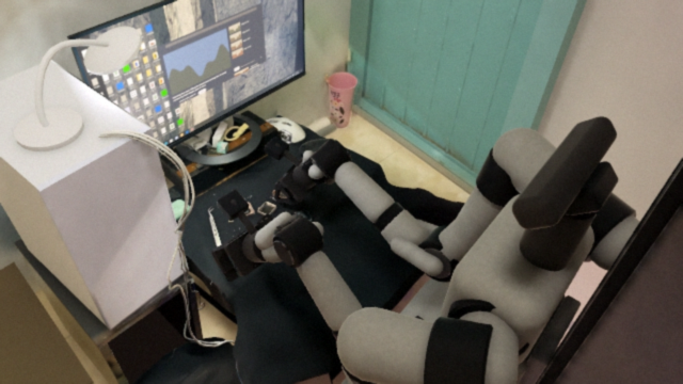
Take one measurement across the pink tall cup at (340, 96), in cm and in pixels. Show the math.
Physical span ≈ 18.7 cm
Opposite edges: (340, 72), (340, 127)
Span in pixels = 127 - 72 = 55 px
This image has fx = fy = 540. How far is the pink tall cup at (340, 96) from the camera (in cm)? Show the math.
Distance = focal length * physical span / span in pixels = 540 * 18.7 / 55 = 183.6 cm
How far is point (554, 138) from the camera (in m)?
1.413
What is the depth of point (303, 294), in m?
1.144
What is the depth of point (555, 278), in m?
0.615
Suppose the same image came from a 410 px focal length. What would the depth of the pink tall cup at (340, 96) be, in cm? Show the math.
Distance = focal length * physical span / span in pixels = 410 * 18.7 / 55 = 139.4 cm
